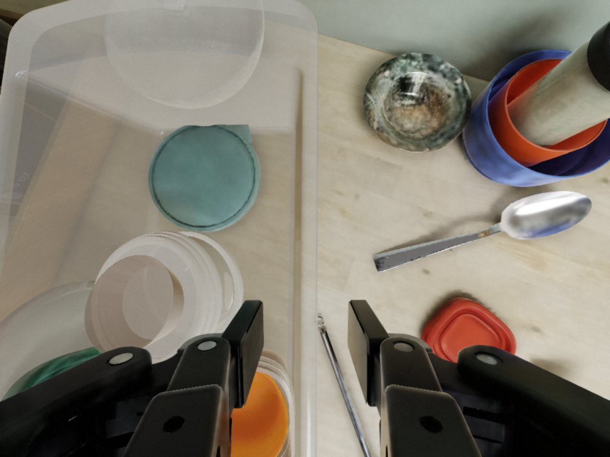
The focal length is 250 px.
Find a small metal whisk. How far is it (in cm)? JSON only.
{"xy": [346, 393], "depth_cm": 21.9}
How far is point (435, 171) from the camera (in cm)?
24.5
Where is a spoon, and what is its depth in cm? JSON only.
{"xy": [534, 221], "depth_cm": 23.0}
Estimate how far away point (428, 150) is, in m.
0.224
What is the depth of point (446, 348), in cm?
22.1
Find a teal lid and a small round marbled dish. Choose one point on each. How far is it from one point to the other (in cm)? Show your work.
Teal lid: at (217, 193), depth ≈ 24.3 cm
Small round marbled dish: at (397, 93), depth ≈ 24.9 cm
Difference across the image ≈ 20.1 cm
Depth difference = 24.9 − 24.3 = 0.6 cm
Distance = √(difference across the image² + depth difference²) = √(20.1² + 0.6²) = 20.1 cm
